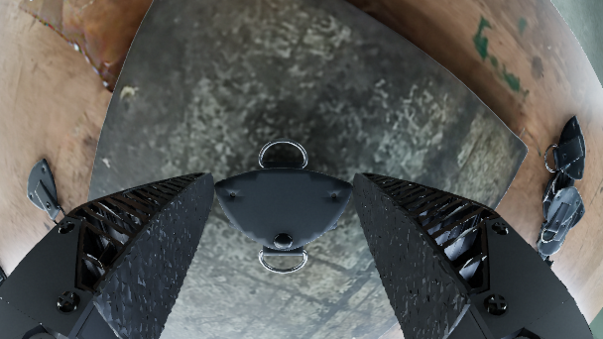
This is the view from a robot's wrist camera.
Prompt: I'd like the distance from the camera to the leather fob at 573,161. (in mm) Digits only.
Response: 121

Prompt: Could you tell me how far to the left or right the leather fob at 573,161 is from the fingers in mm? Digits only. Positive means right.
Response: 233

